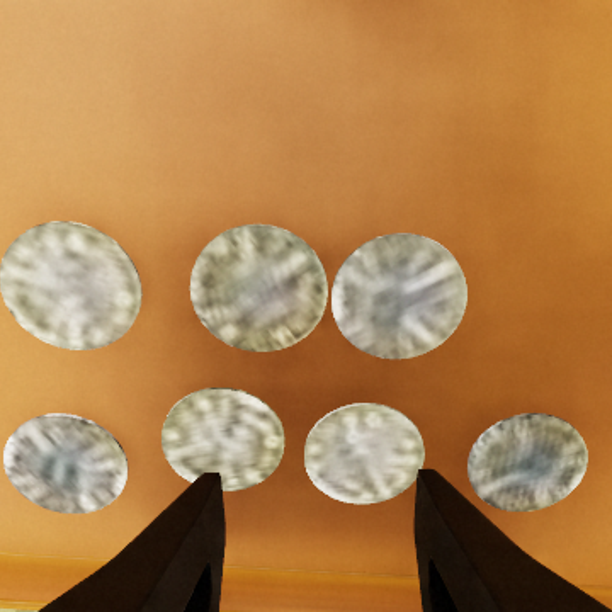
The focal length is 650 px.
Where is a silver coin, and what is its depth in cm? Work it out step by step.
Location: (427, 291)
Edges: (331, 295), (467, 295)
Apparent size = 467 - 331 = 136 px
Real size ~ 2.5 cm
Distance from the camera = focal length * real size / apparent size = 650 * 2.5 / 136 = 11.9 cm
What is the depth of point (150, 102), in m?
0.11
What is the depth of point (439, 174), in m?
0.11
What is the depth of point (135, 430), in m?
0.13
